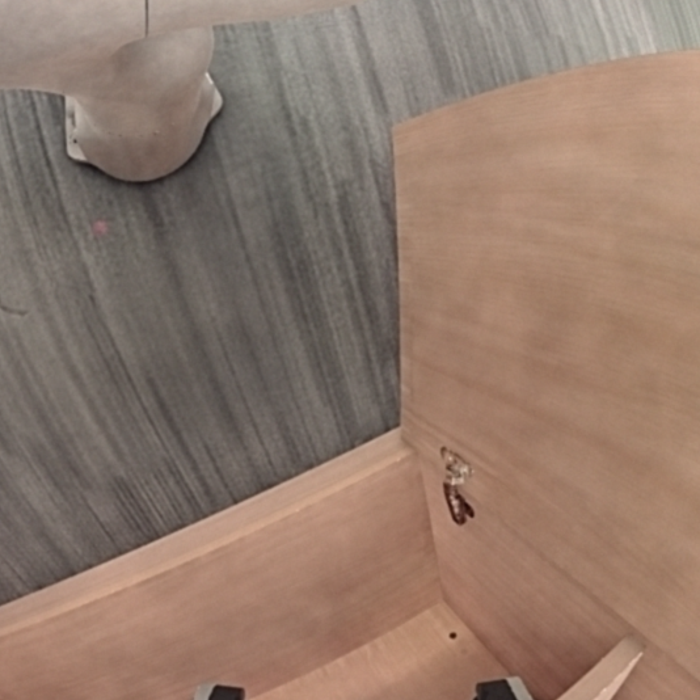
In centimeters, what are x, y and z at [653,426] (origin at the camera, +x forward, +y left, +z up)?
(24.7, -22.2, -4.8)

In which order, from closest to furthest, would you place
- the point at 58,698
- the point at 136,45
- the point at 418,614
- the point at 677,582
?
1. the point at 136,45
2. the point at 677,582
3. the point at 58,698
4. the point at 418,614

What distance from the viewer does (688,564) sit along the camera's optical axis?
0.21 m

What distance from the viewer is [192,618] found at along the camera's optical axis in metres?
0.49

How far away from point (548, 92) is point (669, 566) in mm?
388

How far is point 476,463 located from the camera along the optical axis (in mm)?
454

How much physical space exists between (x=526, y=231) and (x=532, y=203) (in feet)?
0.09

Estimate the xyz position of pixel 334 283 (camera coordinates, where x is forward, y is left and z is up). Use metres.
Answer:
(0.556, 0.020, 0.088)

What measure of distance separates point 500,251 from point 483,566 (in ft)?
1.38

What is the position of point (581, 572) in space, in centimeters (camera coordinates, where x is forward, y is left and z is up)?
(31.2, -22.0, -20.0)

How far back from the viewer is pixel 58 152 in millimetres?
369

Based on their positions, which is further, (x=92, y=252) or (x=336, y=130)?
(x=336, y=130)

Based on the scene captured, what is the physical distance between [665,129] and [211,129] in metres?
0.46

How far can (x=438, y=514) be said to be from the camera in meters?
0.60

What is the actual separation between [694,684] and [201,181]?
0.72 metres

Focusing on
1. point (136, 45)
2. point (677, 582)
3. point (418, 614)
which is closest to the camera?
point (136, 45)

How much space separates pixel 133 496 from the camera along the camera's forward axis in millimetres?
496

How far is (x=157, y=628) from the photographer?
0.47 meters

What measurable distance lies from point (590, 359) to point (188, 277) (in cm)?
43.2

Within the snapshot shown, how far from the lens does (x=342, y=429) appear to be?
24.18 inches

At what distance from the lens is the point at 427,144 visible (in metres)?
0.44

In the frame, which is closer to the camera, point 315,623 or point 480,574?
point 480,574

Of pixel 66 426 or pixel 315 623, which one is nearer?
pixel 66 426
